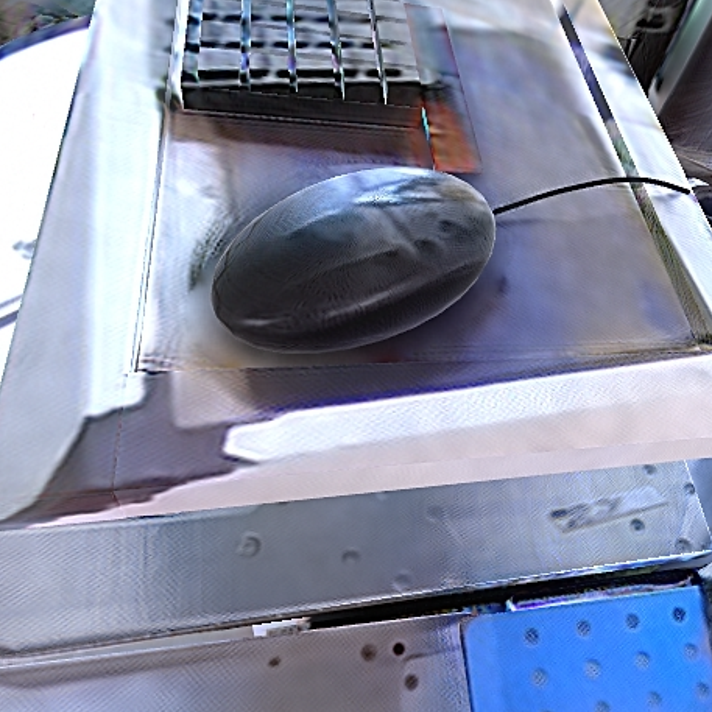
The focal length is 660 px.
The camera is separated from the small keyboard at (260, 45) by 11.3 in.
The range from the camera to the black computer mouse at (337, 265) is 8.4 in.
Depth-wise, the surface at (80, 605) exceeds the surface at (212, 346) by 9.0 in.
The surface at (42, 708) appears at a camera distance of 17.7 in.
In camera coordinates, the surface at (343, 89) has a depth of 11.2 in.
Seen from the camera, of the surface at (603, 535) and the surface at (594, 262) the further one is the surface at (603, 535).
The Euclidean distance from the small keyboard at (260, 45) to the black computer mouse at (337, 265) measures 5.1 in.
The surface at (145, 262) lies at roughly 9.4 in from the camera.
